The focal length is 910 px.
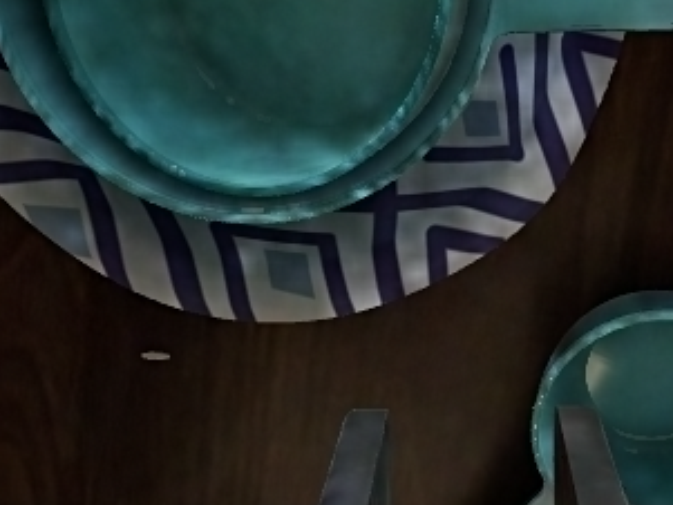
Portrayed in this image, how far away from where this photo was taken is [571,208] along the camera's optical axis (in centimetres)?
22.5

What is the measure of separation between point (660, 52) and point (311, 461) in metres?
0.138

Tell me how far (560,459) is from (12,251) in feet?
0.531

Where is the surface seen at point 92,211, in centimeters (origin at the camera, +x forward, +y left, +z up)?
(20.0, 5.0, 0.9)

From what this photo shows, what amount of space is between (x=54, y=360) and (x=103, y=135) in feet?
0.272

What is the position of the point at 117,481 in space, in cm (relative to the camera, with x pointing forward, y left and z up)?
(25.1, 5.7, -6.0)

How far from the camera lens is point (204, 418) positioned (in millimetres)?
245

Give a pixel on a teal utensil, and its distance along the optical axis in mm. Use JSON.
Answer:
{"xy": [211, 18], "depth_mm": 204}

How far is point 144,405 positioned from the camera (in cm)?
24.6

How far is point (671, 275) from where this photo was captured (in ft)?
0.739

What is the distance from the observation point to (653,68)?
0.708ft

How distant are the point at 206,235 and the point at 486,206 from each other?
62 millimetres

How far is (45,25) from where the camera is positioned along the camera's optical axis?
186mm

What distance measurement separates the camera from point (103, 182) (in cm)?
20.6

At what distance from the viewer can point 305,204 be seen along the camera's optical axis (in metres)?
0.176
